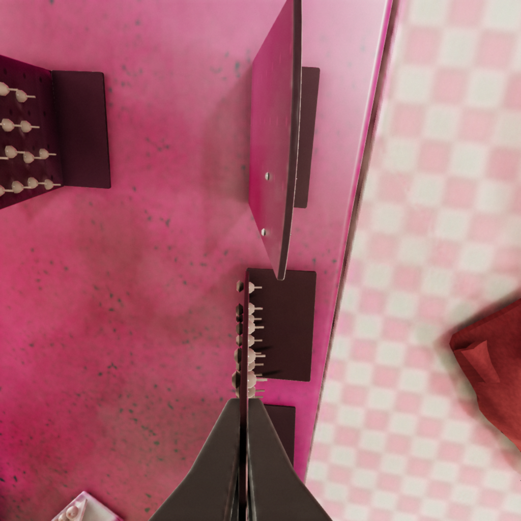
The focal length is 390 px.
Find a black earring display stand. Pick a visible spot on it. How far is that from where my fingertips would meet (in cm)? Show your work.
Where the fingertips would meet: pixel (244, 415), depth: about 10.5 cm
Black earring display stand: pixel (285, 145), depth: about 8.5 cm
Ahead = object depth - fingertip depth = 8.5 - 10.5 = -2.0 cm
Right of the fingertips: about 1.0 cm
Down from the fingertips: about -6.6 cm
Distance = sqrt(ahead^2 + right^2 + down^2) = sqrt((-2.0)^2 + 1.0^2 + (-6.6)^2) = 7.0 cm
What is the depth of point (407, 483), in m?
0.235
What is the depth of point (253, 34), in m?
0.168
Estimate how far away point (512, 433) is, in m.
0.186
